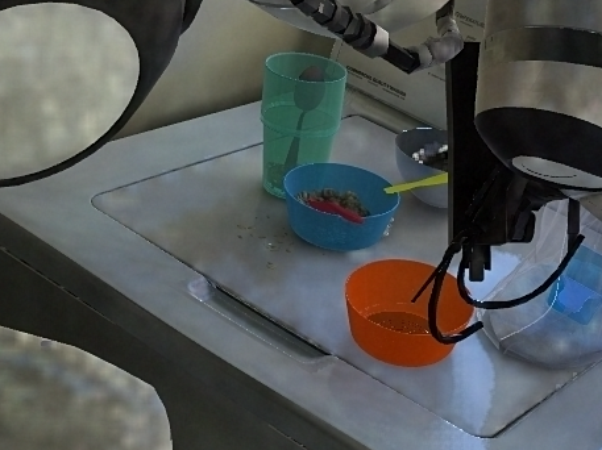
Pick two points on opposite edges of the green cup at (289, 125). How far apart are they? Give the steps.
Real size ≈ 7.9 cm
Edges: (262, 123), (338, 130)
Size in the image = √((338 - 262)² + (130 - 123)²) = 76 px
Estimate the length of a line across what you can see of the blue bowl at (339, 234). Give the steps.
Real size ≈ 11.5 cm
Edges: (287, 207), (396, 207)
Size in the image = 396 - 287 = 109 px
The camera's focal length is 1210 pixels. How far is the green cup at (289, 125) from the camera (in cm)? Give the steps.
Distance from the camera = focal length × real size / size in the image = 1210 × 7.9 / 76 = 125.8 cm
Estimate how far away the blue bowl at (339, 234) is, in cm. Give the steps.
Distance from the camera = focal length × real size / size in the image = 1210 × 11.5 / 109 = 127.7 cm
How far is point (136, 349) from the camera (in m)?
1.12
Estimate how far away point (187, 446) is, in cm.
112.0
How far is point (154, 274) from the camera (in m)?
1.14
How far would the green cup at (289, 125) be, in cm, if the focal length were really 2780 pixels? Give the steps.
Distance from the camera = focal length × real size / size in the image = 2780 × 7.9 / 76 = 289.0 cm
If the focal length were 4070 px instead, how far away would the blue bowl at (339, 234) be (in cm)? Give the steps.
Distance from the camera = focal length × real size / size in the image = 4070 × 11.5 / 109 = 429.4 cm
